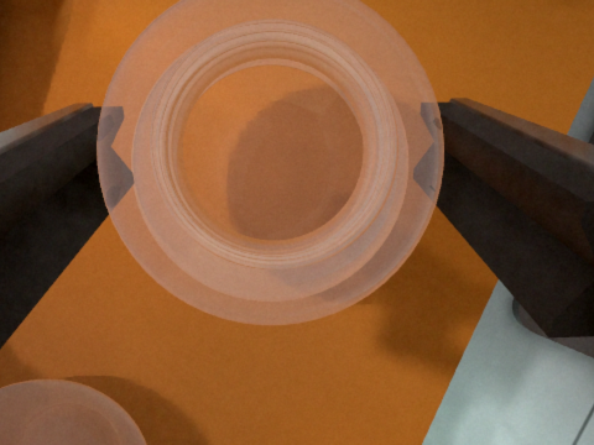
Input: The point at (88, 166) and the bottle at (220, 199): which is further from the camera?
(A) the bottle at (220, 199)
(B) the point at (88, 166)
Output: A
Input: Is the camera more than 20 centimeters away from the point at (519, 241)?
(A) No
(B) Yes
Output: A
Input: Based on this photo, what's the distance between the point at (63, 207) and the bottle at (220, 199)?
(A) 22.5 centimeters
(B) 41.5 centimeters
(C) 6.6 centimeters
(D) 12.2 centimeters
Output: D
